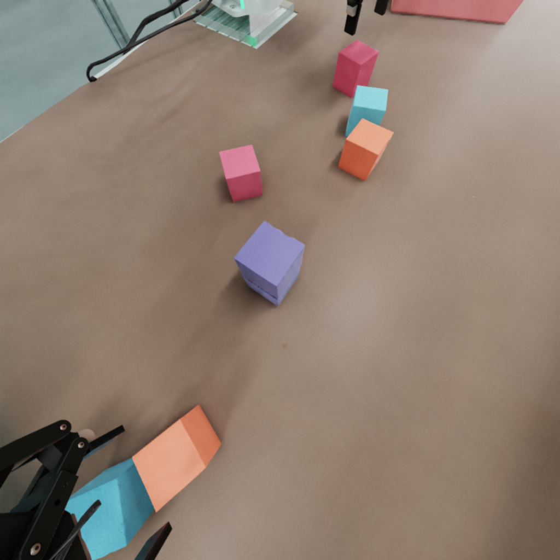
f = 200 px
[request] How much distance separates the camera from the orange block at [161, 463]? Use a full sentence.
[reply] From where the picture was taken, the orange block at [161, 463] is about 0.222 m away.
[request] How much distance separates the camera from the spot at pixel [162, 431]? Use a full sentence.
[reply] From where the picture was taken, the spot at pixel [162, 431] is about 0.281 m away.
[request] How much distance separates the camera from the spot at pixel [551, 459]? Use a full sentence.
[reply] From where the picture was taken, the spot at pixel [551, 459] is about 0.266 m away.
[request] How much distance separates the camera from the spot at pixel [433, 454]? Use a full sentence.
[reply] From where the picture was taken, the spot at pixel [433, 454] is about 0.269 m away.
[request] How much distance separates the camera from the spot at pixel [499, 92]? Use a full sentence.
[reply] From where the picture was taken, the spot at pixel [499, 92] is about 0.467 m away.
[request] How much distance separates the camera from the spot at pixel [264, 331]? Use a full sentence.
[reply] From where the picture was taken, the spot at pixel [264, 331] is about 0.318 m away.
